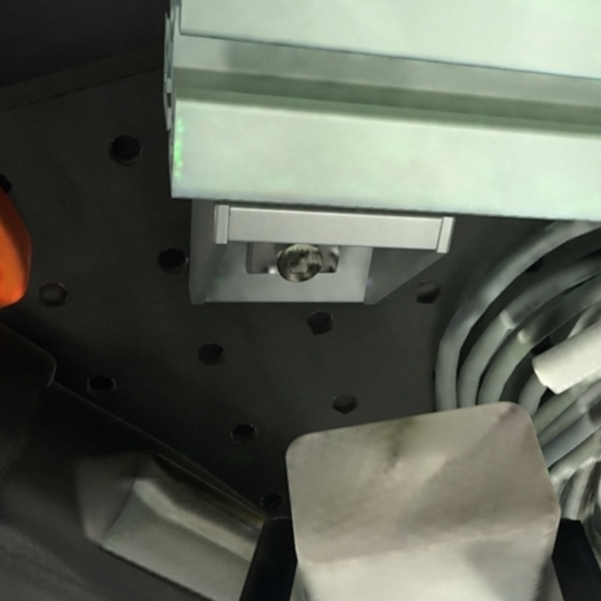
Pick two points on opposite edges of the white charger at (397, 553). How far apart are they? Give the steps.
Real size ≈ 3.6 cm
Opposite edges: (299, 570), (557, 527)
Size in pixels = √((557 - 299)² + (570 - 527)²) = 262 px
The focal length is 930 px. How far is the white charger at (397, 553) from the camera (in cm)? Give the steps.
Distance from the camera = focal length · real size / size in pixels = 930 · 3.6 / 262 = 12.8 cm
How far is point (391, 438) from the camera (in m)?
0.139
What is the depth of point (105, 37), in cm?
17.2
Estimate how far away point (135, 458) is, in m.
0.184
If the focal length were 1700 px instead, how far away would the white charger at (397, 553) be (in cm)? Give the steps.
Distance from the camera = focal length · real size / size in pixels = 1700 · 3.6 / 262 = 23.4 cm
